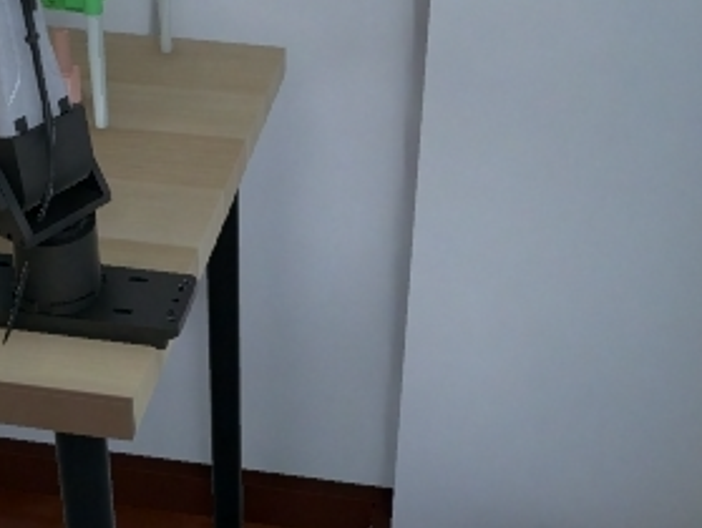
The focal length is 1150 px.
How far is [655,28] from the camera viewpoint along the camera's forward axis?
1157 mm

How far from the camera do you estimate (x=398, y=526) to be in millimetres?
1586

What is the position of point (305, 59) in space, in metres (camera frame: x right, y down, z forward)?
(-0.052, -0.234, 1.299)

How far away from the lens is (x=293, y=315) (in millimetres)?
1512

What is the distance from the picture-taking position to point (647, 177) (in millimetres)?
1257

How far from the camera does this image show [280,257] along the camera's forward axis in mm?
1462

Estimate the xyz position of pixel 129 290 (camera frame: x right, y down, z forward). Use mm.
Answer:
(-168, 19, 876)

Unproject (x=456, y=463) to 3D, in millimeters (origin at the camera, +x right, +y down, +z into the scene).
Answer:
(135, 254, 1515)

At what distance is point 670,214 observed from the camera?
1.28m

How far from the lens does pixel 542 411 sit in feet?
4.78

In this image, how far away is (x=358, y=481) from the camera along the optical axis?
5.461 feet

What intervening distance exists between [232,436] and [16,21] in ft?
2.87

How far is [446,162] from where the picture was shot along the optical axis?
1259 mm
